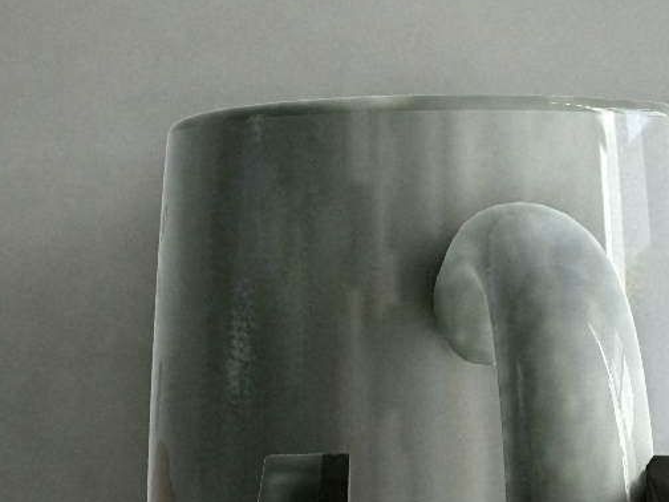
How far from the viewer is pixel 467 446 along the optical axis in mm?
140

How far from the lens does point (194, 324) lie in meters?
0.159

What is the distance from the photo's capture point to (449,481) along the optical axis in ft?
0.458

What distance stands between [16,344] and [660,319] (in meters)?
0.137

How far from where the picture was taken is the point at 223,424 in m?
0.153

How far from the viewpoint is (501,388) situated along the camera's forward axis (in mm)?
100

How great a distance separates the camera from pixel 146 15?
229mm

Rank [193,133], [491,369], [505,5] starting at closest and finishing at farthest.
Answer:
[491,369], [193,133], [505,5]

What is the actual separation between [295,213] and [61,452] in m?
0.111

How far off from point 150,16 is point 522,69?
0.074 metres

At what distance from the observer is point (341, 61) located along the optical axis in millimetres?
229

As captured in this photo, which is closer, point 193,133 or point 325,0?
point 193,133

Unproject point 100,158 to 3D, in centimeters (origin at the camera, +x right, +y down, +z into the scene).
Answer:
(-4.6, -1.8, 23.1)

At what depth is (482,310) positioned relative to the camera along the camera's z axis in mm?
135

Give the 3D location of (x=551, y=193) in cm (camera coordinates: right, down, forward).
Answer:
(2.7, -0.7, 14.2)

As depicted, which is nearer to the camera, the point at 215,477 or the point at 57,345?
the point at 215,477

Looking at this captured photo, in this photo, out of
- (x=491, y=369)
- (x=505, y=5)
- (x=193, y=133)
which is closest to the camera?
(x=491, y=369)

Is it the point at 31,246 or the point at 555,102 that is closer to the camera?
the point at 555,102

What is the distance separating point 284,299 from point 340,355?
0.035 ft

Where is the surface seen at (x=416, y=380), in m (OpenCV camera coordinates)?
(0.010, 0.016, 0.141)

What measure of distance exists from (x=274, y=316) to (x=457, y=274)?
0.092 feet

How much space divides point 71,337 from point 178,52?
0.200 feet

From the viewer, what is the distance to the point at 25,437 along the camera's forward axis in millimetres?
235
